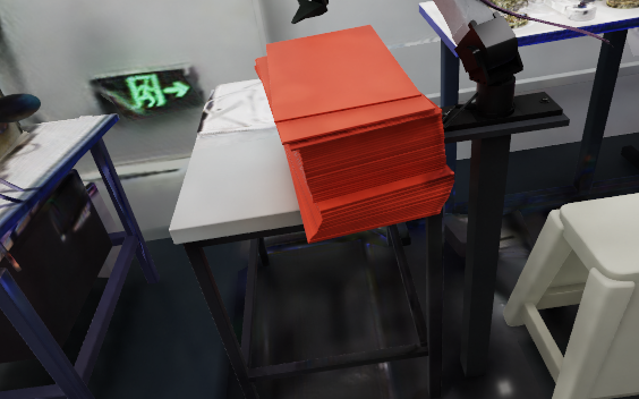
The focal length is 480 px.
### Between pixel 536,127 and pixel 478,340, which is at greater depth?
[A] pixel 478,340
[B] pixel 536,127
A

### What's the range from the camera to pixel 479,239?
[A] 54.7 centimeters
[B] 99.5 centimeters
B

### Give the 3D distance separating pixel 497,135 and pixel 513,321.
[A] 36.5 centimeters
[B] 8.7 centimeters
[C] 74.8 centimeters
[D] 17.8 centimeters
C

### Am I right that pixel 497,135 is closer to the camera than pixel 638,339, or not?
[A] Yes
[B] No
A

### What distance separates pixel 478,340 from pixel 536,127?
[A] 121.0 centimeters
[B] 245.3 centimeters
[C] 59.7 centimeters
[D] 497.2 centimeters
C

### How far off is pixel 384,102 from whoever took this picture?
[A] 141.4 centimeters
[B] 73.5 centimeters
B

